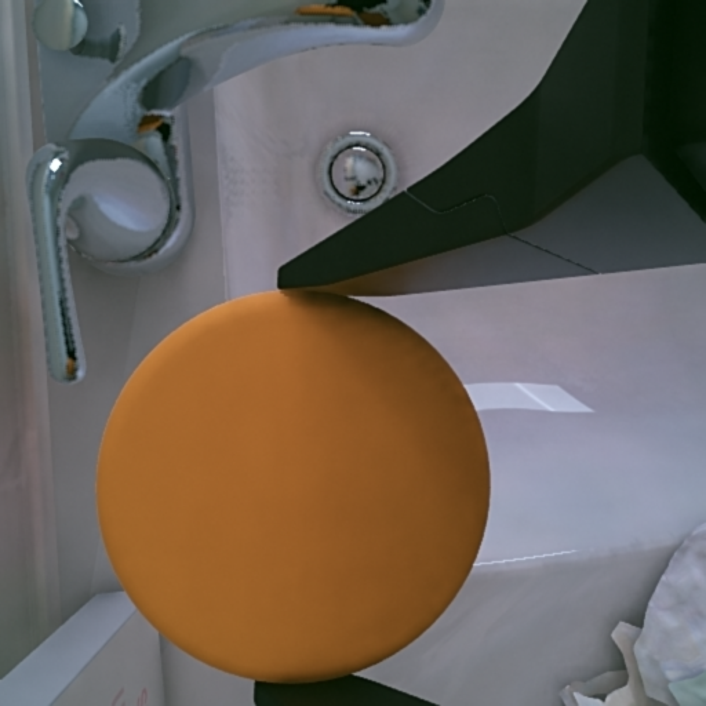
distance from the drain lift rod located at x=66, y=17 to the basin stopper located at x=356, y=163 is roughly 0.212 metres
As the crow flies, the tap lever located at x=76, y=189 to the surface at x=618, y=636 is 0.254 metres.
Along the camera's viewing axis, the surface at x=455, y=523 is 0.113 metres out.
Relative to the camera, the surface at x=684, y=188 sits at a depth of 0.066 metres.
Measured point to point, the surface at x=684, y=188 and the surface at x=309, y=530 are 0.080 metres apart.
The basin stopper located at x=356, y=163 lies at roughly 0.385 metres from the camera.
